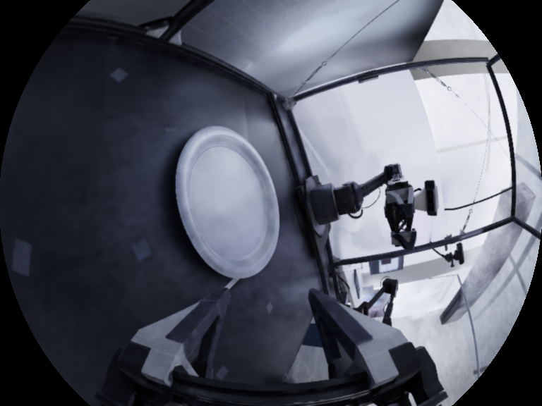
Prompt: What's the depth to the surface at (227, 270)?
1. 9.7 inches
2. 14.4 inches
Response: 1.

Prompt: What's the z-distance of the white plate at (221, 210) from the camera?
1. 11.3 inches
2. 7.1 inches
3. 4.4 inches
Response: 1.

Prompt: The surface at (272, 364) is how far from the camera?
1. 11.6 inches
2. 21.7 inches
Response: 1.

